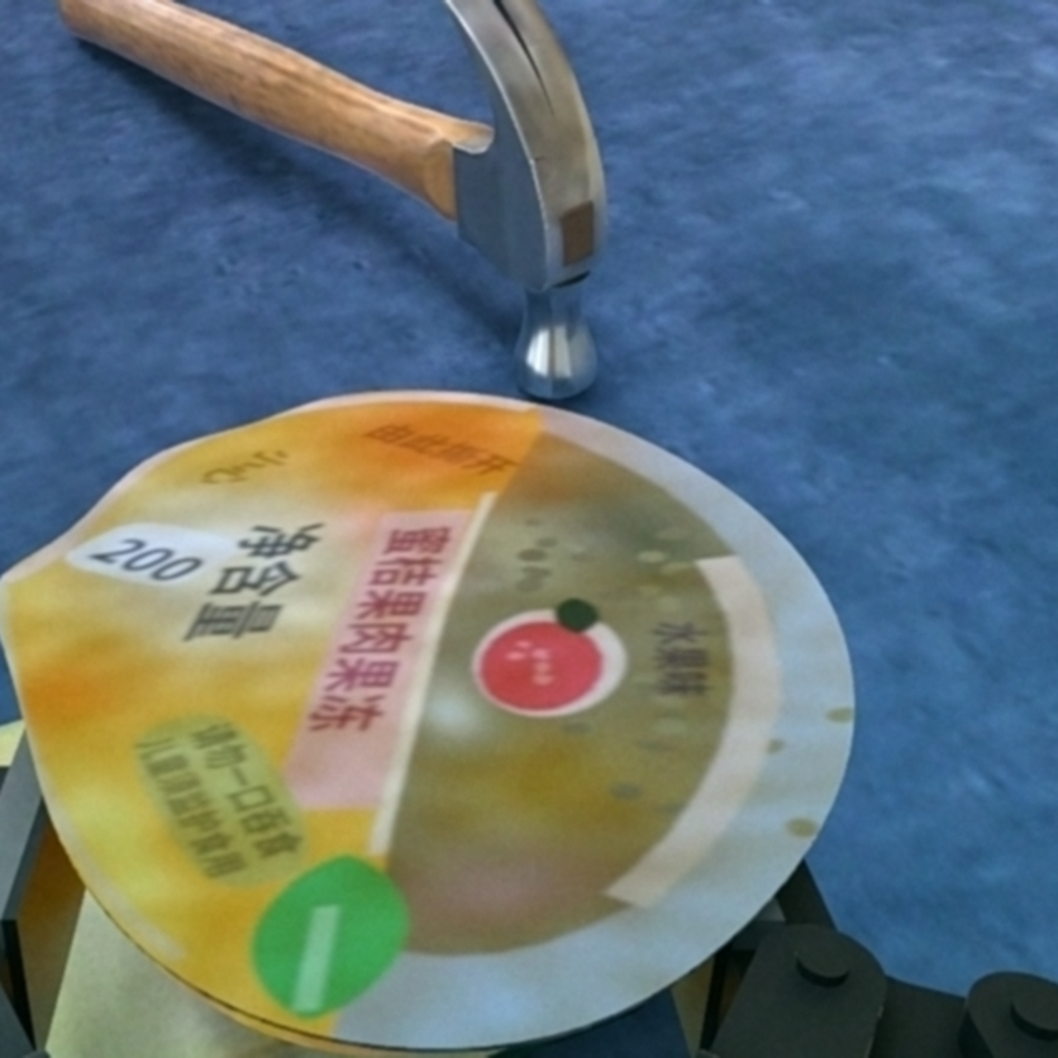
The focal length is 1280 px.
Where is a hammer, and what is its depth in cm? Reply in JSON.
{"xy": [533, 151], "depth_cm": 28.6}
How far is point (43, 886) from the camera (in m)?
0.14
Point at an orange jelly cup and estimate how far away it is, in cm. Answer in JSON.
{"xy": [498, 843], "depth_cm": 13.3}
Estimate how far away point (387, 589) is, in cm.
16.0
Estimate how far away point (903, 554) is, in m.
0.28
